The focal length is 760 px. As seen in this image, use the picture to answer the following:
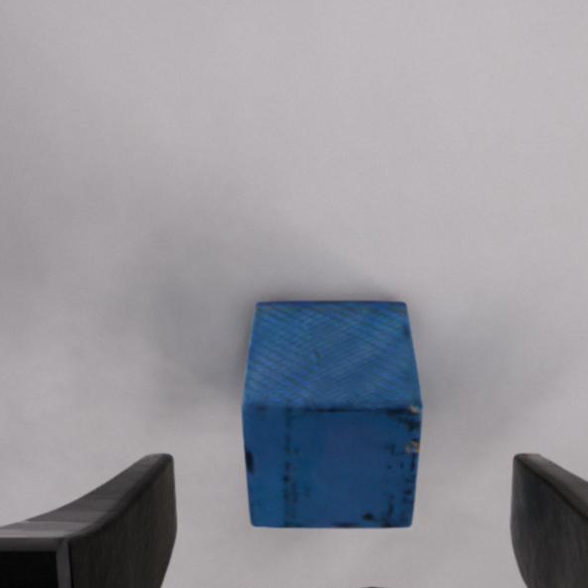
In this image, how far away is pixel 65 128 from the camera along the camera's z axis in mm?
216

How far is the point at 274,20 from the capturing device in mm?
197

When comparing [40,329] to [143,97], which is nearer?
[143,97]

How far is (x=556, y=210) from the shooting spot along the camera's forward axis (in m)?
0.224

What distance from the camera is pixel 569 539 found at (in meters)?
0.143

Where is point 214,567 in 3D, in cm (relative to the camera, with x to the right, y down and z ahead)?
(-3.3, 11.5, 32.3)

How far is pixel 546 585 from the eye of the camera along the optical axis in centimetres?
15.6

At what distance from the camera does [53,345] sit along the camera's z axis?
25.9cm

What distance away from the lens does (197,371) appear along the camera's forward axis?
263 mm

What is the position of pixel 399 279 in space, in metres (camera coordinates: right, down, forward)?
(0.034, -0.005, 0.240)

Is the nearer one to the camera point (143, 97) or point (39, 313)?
point (143, 97)

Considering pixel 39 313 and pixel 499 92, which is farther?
pixel 39 313

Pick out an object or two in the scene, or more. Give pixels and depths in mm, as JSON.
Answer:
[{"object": "blue block", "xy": [342, 447], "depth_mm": 211}]

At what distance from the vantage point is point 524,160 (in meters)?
0.216

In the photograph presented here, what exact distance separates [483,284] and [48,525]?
15.5 centimetres

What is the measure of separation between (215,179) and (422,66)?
67mm

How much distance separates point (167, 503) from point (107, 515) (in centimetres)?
3.7

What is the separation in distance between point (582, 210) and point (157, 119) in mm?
127
